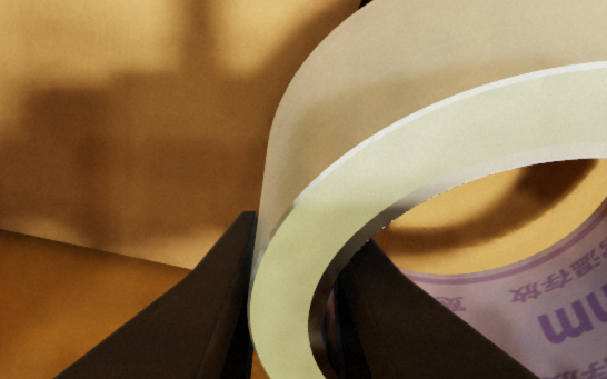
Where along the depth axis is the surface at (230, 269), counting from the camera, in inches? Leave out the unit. 3.3
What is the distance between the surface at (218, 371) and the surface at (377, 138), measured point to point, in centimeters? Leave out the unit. 3.9
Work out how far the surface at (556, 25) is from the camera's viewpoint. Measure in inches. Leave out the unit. 3.1
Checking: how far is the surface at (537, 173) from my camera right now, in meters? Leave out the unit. 0.169
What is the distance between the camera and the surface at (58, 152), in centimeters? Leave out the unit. 15.5
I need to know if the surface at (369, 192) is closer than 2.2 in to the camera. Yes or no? No.
